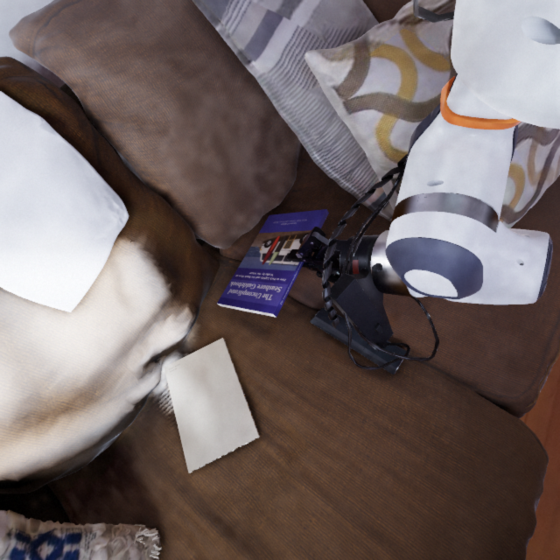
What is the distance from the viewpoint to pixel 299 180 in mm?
799

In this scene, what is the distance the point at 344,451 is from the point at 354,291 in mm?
256

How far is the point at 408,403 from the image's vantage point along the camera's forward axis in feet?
1.65

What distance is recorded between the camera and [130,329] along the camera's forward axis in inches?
19.60

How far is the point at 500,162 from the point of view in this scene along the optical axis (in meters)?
0.29

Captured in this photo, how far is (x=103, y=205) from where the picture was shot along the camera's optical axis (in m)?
0.46

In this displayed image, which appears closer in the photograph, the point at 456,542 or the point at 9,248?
the point at 9,248

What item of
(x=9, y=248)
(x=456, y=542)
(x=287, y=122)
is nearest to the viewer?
(x=9, y=248)

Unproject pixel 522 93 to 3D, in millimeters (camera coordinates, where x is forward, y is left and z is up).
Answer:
(114, -86, 66)

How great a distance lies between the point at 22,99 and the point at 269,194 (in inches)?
16.79

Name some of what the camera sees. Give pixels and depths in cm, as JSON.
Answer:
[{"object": "purple guidebook", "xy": [267, 262], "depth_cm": 60.7}, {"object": "thin white rectangular slab", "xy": [214, 400], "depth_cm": 55.6}]

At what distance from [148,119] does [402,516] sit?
68.2 cm

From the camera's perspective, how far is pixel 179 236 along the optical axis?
1.854ft

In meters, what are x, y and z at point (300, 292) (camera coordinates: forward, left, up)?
(0.659, -0.042, -0.026)

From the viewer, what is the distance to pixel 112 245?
45.6 cm

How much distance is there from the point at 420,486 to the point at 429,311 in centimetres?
27.3

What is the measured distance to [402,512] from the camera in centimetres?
43.1

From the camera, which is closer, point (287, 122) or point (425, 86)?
point (425, 86)
